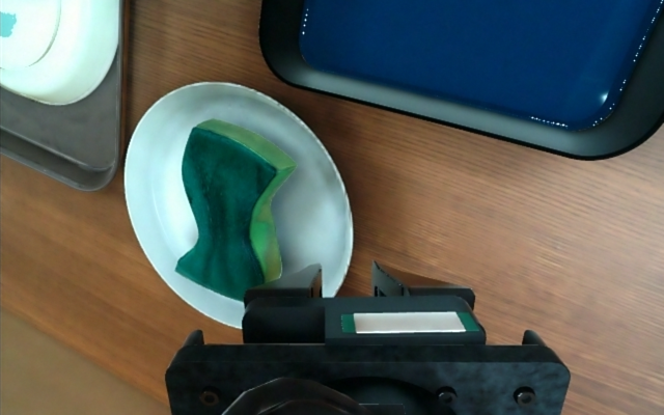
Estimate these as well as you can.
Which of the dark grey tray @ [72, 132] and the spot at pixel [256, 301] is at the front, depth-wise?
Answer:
The spot at pixel [256, 301].
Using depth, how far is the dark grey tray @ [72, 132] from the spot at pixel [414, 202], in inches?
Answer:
11.5 inches.
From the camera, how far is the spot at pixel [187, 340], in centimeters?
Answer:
10.2 centimeters.
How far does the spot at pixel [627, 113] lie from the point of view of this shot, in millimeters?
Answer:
170 millimeters.
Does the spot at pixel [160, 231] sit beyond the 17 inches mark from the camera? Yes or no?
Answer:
No.
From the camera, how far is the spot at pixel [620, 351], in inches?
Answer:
8.9 inches.
